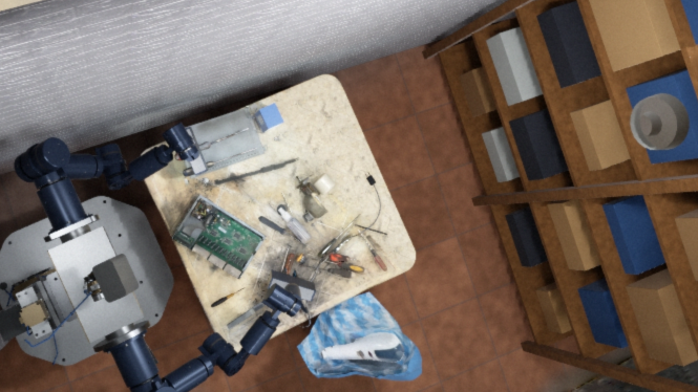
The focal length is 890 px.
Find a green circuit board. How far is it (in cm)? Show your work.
Pixel: (228, 254)
Edge pixels: (214, 264), (238, 224)
Size in pixels = sqrt((238 - 214)^2 + (264 - 224)^2) = 47 px
True size ≈ 16.7 cm
Distance = focal length * true size / size in pixels = 890 * 16.7 / 47 = 316.2 cm
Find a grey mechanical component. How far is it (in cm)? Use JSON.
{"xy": [317, 212], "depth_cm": 322.5}
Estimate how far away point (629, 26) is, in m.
2.686
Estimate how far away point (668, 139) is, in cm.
166.5
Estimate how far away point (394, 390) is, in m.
3.988
